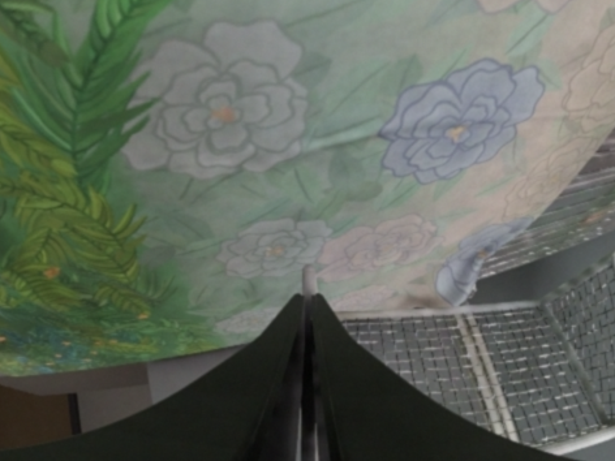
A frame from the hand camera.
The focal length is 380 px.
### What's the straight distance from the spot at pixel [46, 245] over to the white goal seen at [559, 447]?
283 mm.

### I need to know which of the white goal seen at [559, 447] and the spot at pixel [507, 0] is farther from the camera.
The spot at pixel [507, 0].

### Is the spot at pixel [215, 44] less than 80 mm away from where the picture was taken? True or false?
False.

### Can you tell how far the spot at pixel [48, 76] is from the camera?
120 mm.

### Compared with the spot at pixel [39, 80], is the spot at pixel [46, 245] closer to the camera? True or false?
False.

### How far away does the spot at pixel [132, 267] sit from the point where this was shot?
266 mm.

